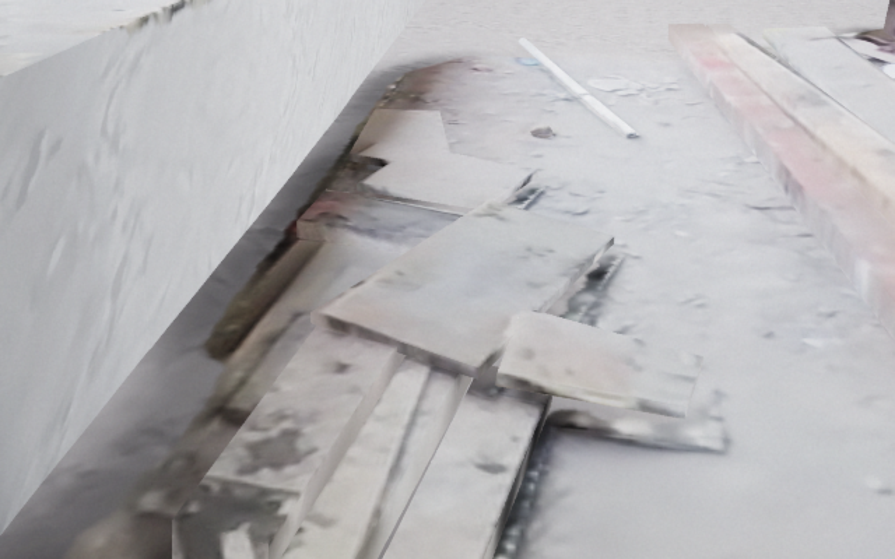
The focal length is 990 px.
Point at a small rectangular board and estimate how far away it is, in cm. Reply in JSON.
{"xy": [550, 345], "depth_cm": 90.1}
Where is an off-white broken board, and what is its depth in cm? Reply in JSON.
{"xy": [462, 182], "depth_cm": 135.8}
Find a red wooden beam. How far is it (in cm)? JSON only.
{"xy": [824, 204], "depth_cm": 130.4}
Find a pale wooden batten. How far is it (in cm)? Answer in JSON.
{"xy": [848, 141], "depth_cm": 141.0}
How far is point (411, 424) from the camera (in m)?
0.778
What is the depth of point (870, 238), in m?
1.193
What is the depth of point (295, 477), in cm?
68.7
